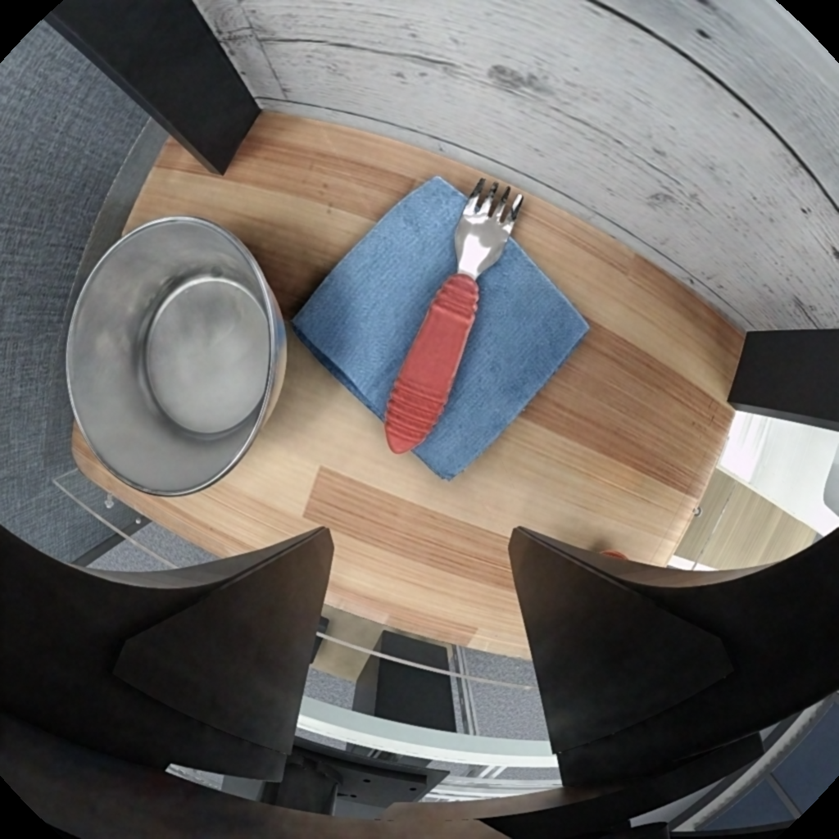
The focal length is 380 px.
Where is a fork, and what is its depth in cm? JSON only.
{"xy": [484, 245], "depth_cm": 16.1}
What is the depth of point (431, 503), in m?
0.188
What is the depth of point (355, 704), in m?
0.684
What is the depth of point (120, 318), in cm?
15.1
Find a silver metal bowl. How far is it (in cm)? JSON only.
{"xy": [158, 298], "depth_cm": 16.4}
